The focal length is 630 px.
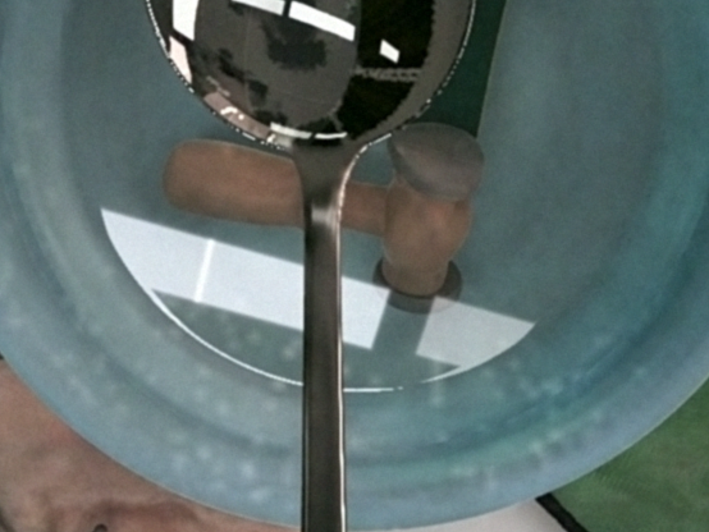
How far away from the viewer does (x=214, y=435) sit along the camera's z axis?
21.5 centimetres

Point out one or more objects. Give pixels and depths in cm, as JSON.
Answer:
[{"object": "mallet", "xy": [440, 188], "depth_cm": 21.4}]

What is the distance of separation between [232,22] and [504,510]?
272 mm

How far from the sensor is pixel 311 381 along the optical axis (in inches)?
5.50

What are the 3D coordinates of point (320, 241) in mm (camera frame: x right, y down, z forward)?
(-8, -6, 144)

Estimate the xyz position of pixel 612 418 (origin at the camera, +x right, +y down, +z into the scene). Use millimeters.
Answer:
(80, 47, 195)

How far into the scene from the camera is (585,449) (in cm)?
19.6

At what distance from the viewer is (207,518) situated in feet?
0.983

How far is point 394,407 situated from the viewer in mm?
240

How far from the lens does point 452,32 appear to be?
137 mm

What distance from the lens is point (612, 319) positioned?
21.6 cm

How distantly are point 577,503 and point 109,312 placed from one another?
0.765 feet

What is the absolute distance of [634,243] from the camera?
22.3 cm
